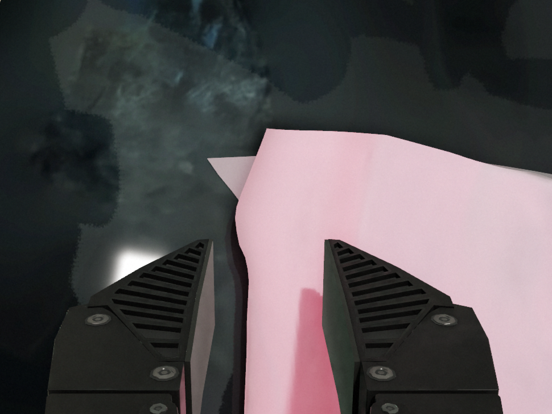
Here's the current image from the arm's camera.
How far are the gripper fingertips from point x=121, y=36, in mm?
Right now, point x=121, y=36 is 120 millimeters from the gripper tips.

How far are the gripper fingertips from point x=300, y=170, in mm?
Right now, point x=300, y=170 is 61 millimeters from the gripper tips.

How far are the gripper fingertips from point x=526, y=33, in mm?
Right now, point x=526, y=33 is 177 millimeters from the gripper tips.

